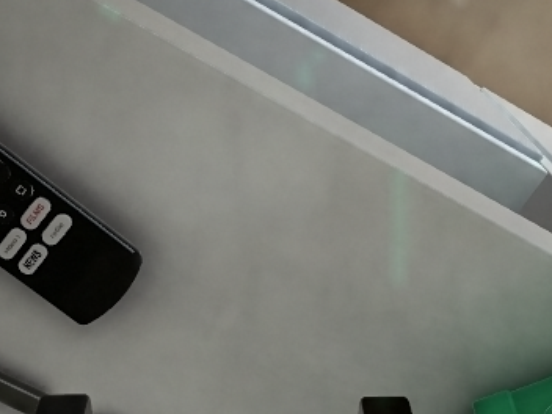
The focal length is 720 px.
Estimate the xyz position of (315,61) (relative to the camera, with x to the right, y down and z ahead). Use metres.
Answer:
(0.024, -0.089, 0.445)

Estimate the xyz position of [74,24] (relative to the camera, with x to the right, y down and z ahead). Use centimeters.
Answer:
(-6.8, -6.2, 24.3)

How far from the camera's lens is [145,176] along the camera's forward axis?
10.32 inches

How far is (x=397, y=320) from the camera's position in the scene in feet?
0.915

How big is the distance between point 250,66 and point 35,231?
0.100 meters

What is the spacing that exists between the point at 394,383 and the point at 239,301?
7.1 cm

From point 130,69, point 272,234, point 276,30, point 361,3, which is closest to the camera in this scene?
point 130,69

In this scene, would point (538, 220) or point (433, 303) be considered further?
point (538, 220)

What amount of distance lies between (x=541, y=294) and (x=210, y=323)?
12.6cm

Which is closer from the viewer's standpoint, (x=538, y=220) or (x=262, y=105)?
(x=262, y=105)

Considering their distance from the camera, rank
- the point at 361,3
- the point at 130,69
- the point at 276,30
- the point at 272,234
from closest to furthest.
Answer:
the point at 130,69 → the point at 272,234 → the point at 276,30 → the point at 361,3

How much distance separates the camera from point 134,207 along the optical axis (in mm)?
267

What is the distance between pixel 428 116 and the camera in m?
0.455

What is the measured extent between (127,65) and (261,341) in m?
0.118

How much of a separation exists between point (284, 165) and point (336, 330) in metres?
0.070

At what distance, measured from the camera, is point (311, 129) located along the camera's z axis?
9.95 inches

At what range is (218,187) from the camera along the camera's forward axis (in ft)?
0.861

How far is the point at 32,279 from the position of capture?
10.22 inches

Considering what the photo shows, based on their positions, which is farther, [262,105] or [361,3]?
[361,3]

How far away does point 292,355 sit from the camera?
0.287 m

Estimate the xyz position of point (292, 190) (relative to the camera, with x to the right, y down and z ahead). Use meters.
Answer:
(0.006, -0.006, 0.261)

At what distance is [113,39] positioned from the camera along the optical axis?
0.245m

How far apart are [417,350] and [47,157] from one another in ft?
0.521
